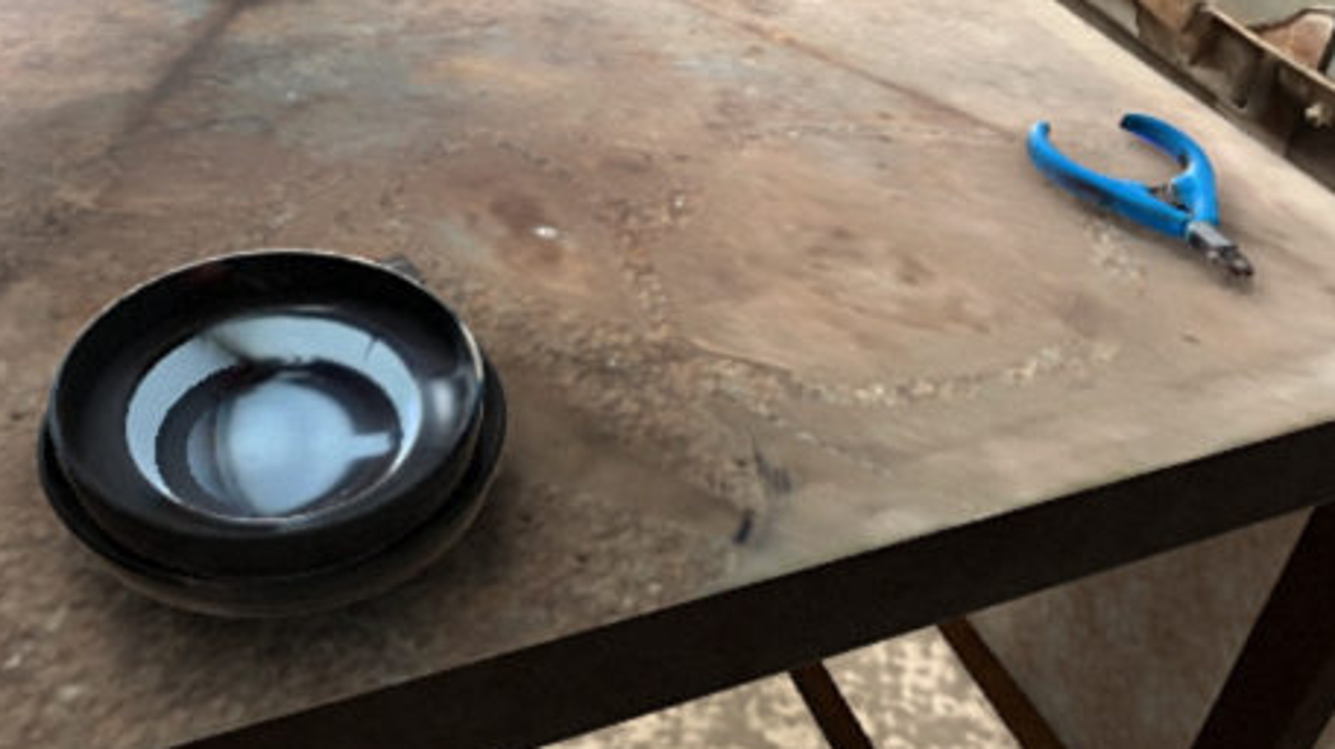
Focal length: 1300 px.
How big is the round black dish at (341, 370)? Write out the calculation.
Real size ≈ 9.7 cm
Edges: (46, 413), (483, 413)
Size in pixels = 483 − 46 = 437 px
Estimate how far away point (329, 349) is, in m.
0.34
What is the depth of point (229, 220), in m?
0.40
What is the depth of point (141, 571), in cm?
27.2
